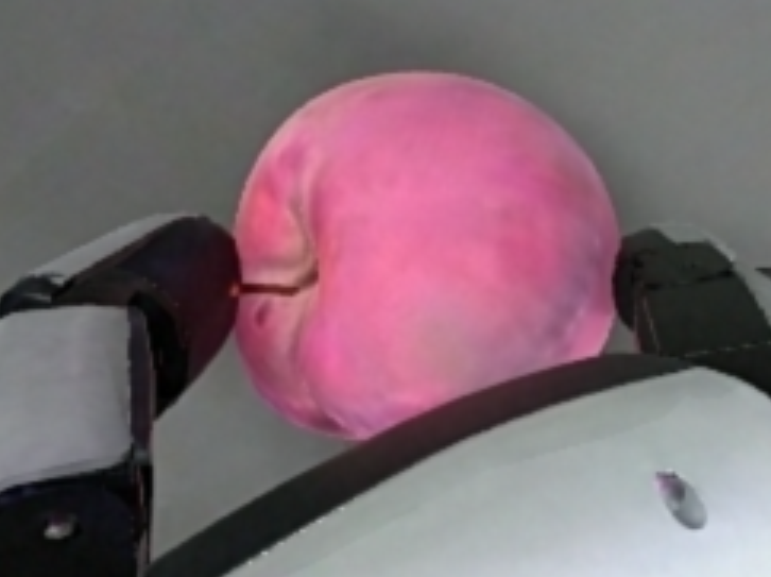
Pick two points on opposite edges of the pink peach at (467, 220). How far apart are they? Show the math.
Real size ≈ 7.4 cm
Edges: (239, 304), (598, 172)
Size in the image = sqrt((598 - 239)^2 + (304 - 172)^2) = 382 px
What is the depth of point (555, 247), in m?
0.182
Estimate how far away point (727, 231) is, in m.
0.270
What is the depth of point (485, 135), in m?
0.186
